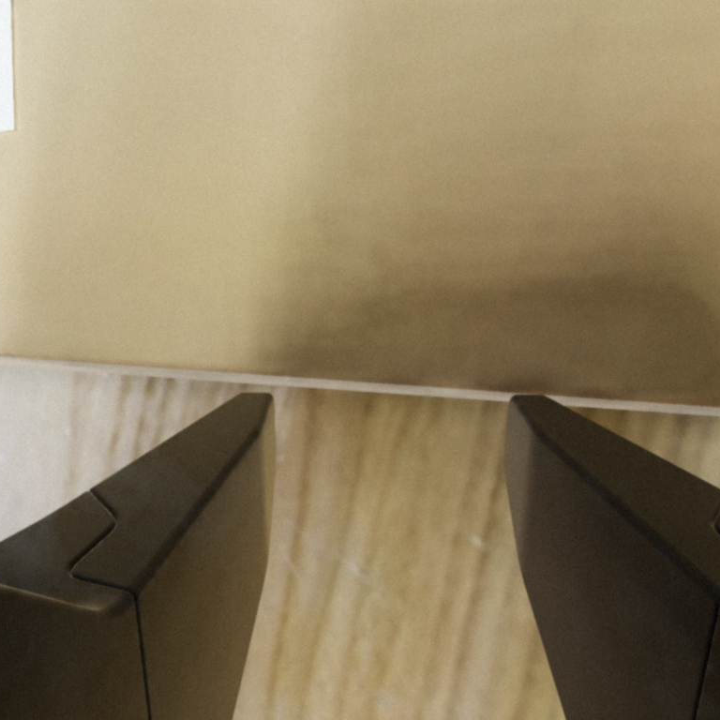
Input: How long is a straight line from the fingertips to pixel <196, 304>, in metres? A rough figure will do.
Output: 0.05 m
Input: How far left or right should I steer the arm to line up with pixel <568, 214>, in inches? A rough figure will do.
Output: 1 in to the right
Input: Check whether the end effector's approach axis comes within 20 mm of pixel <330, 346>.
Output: yes
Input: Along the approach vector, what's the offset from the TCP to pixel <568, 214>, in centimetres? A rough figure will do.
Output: 2 cm
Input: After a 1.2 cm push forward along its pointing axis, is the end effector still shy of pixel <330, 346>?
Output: yes
